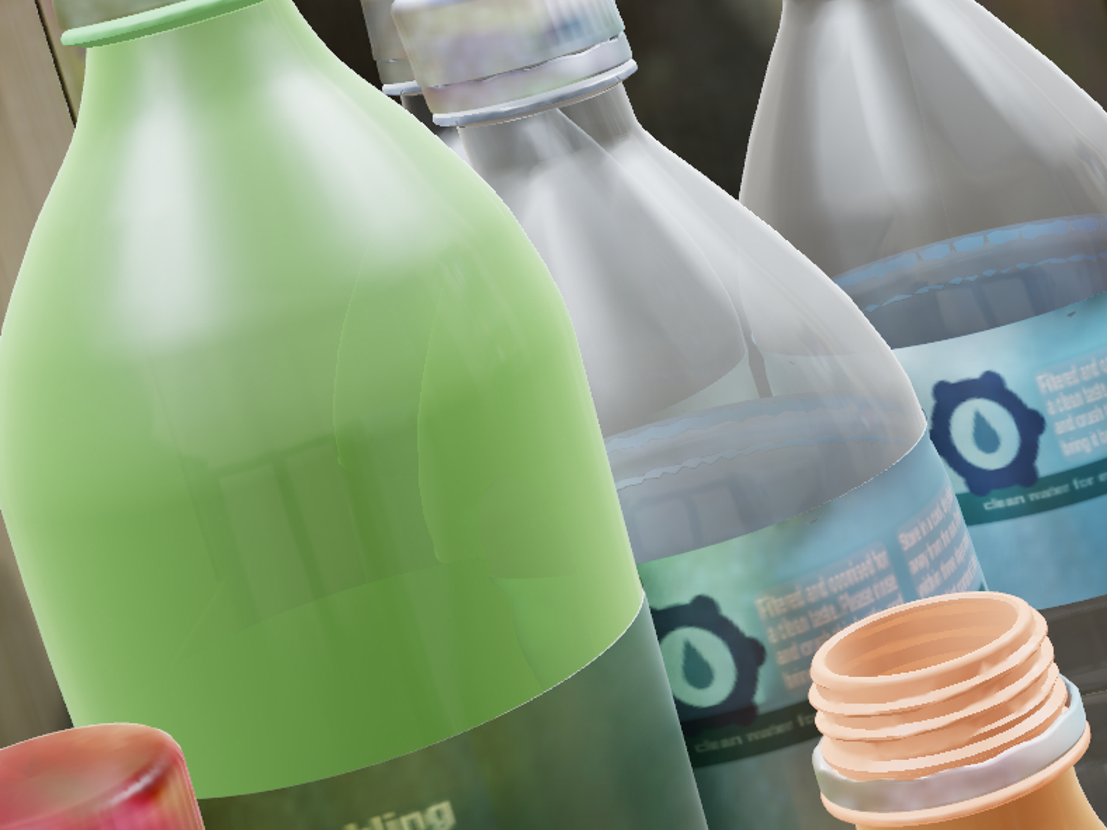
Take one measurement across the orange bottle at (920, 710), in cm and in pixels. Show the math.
Actual span ~ 3.0 cm
Edge pixels: (817, 710), (1084, 710)
Span in pixels = 1084 - 817 = 267 px
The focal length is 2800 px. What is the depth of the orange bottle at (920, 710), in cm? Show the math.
Distance = focal length * actual span / span in pixels = 2800 * 3.0 / 267 = 31.5 cm
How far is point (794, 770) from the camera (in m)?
0.370
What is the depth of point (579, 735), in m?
0.318
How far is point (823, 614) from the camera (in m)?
0.368
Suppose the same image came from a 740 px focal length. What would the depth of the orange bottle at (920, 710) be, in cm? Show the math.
Distance = focal length * actual span / span in pixels = 740 * 3.0 / 267 = 8.3 cm
